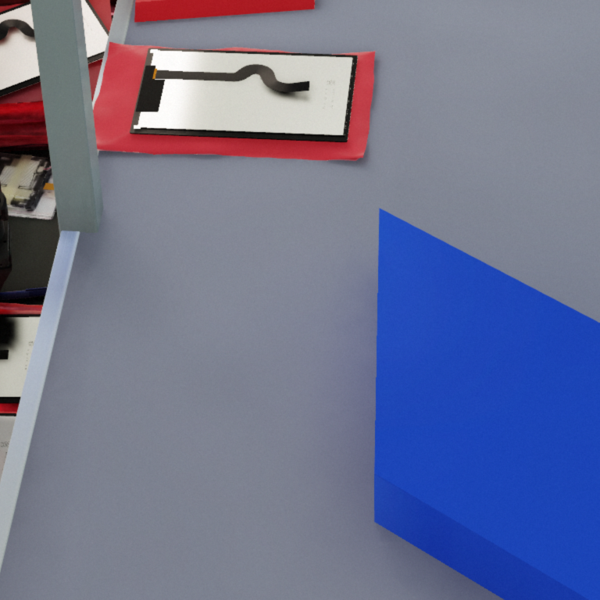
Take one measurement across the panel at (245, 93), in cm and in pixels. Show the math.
Actual size ~ 22.7 cm
Edge pixels: (139, 90), (352, 98)
Size in pixels = sqrt((352 - 139)**2 + (98 - 90)**2) = 213 px
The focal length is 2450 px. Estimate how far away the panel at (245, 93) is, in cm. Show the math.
Distance = focal length * actual size / size in pixels = 2450 * 22.7 / 213 = 261.1 cm
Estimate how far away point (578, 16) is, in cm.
268.5
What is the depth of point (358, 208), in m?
2.476
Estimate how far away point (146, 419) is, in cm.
227.9
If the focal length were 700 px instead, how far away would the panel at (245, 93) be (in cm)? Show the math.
Distance = focal length * actual size / size in pixels = 700 * 22.7 / 213 = 74.6 cm
